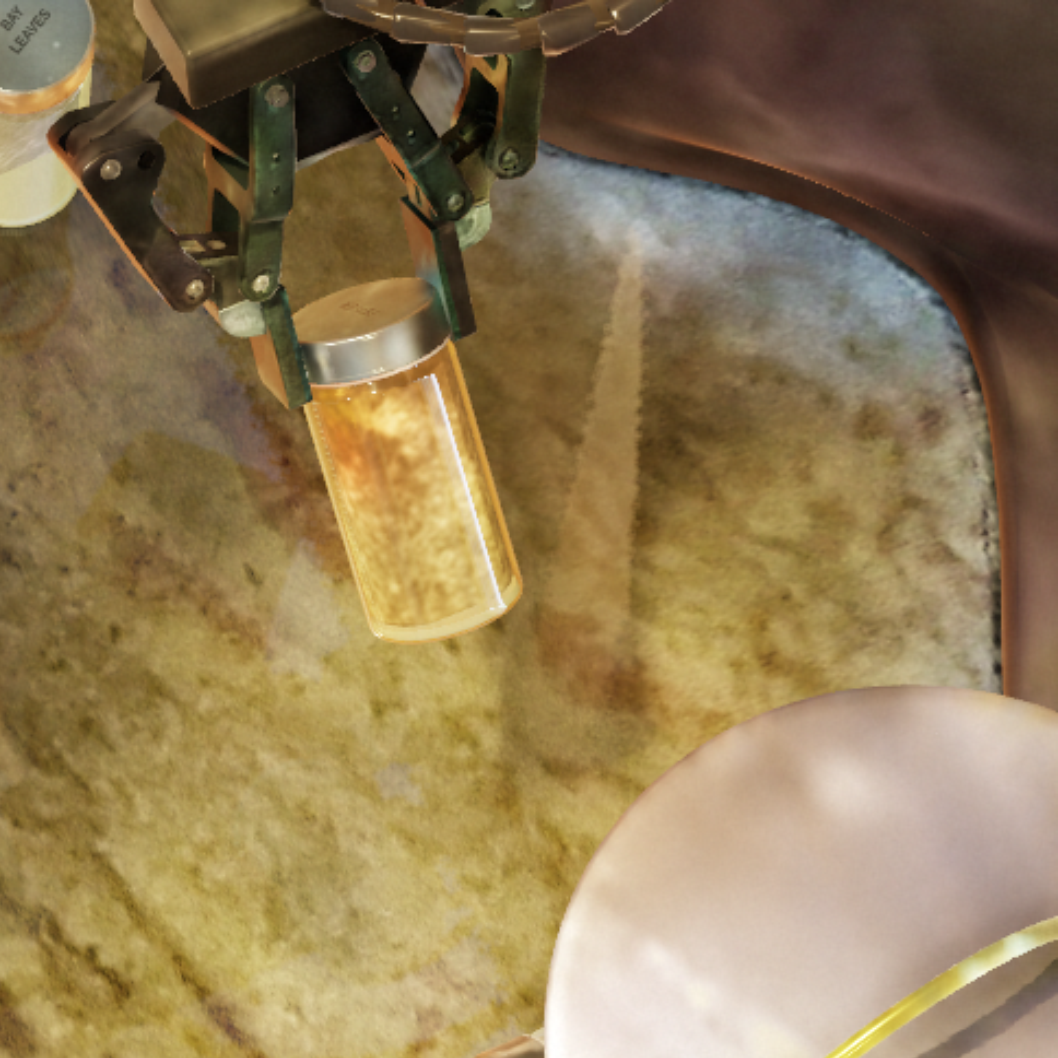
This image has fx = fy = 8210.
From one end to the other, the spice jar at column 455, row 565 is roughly 0.10 m.
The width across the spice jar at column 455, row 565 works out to 0.04 m.
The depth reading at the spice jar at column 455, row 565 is 2.23 m.
